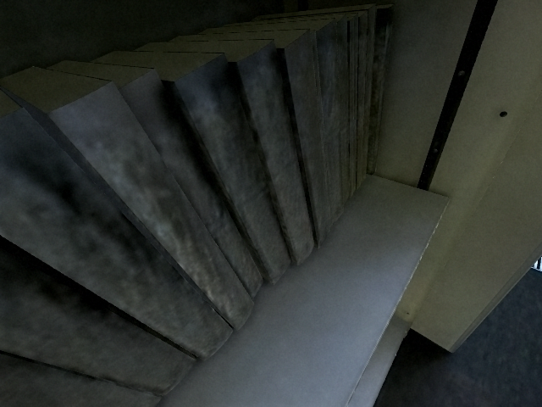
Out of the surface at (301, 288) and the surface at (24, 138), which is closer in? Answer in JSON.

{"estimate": "surface at (24, 138)"}

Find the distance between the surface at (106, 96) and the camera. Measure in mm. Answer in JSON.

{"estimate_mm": 103}

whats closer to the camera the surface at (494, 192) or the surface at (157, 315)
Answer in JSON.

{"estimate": "surface at (157, 315)"}

